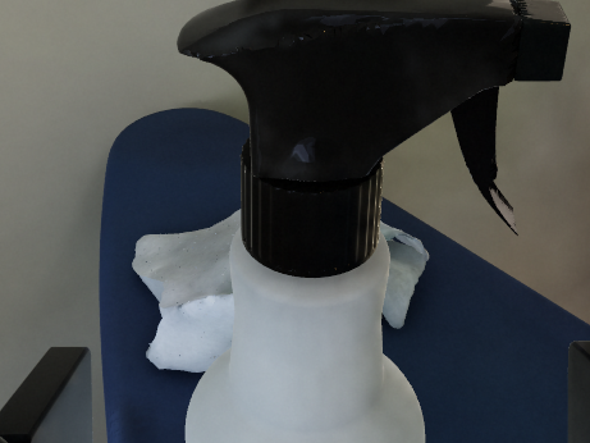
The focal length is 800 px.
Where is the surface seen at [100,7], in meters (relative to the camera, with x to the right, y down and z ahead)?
(-0.137, -0.151, 0.545)

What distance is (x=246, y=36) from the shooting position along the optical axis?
157 millimetres

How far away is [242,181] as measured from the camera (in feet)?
0.597

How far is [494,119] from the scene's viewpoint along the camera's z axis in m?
0.167

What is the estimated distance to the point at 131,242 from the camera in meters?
0.488

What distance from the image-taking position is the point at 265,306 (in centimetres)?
18.8

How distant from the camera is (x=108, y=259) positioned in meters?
0.478

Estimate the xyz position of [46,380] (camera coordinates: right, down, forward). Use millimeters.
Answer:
(-39, 24, 128)

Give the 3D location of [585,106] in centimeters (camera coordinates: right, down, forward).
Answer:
(33.8, -13.5, 92.9)

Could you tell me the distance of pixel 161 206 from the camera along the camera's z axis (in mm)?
515

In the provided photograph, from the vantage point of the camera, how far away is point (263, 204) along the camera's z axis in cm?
17.6

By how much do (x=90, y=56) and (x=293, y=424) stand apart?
41.9 cm

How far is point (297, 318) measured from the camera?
0.187 m
